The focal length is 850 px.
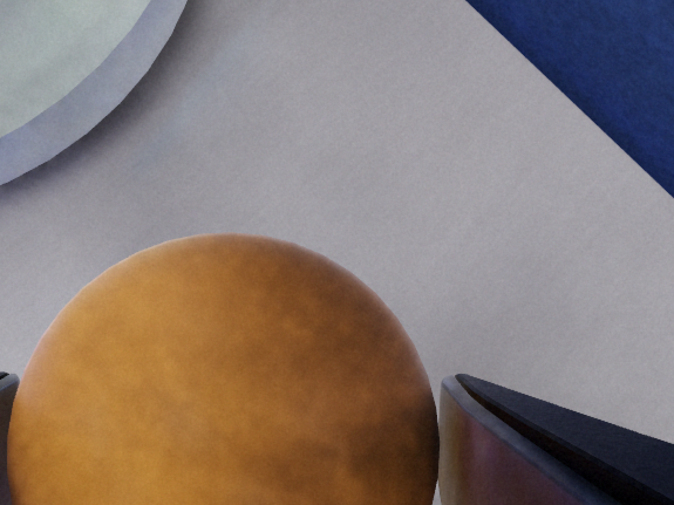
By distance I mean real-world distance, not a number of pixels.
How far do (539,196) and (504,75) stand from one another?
0.121 feet

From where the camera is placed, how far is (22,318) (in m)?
0.222

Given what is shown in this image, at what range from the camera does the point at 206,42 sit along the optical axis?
245 mm

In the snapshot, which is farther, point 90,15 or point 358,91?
point 358,91

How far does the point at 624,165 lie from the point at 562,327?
0.163ft

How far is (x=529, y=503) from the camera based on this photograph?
0.064 m

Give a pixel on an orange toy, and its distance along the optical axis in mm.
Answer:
(142, 465), 69 mm

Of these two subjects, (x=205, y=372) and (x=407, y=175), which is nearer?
(x=205, y=372)

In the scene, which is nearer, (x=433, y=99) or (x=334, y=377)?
(x=334, y=377)

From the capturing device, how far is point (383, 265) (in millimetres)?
230

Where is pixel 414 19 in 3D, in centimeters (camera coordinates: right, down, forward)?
(2.2, -6.7, 24.9)

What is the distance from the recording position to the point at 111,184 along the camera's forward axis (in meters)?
0.233

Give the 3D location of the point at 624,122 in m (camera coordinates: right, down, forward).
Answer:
(0.081, -0.037, 0.246)

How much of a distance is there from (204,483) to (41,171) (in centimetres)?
18.4

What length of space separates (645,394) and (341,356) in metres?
0.172

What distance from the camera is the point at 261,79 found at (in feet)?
0.796

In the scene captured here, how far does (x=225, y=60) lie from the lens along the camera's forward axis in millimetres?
244

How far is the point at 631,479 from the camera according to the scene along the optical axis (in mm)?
54
